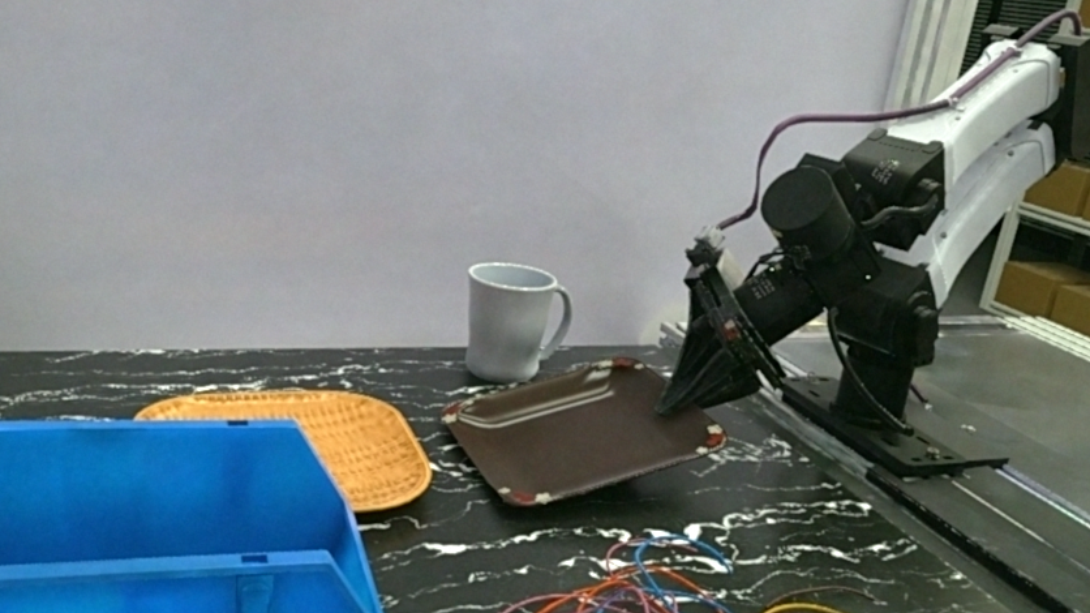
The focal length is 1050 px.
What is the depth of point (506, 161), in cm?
111.5
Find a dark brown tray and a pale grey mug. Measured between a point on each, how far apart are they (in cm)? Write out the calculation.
Dark brown tray: at (548, 431), depth ~ 86.8 cm
Pale grey mug: at (494, 334), depth ~ 96.5 cm
Gap across the image ~ 9.7 cm
Depth gap = 96.5 - 86.8 = 9.7 cm
Straight-line distance = sqrt(gap across the image**2 + depth gap**2) = sqrt(9.7**2 + 9.7**2) = 13.7 cm
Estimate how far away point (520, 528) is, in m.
0.734
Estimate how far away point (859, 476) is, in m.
0.922
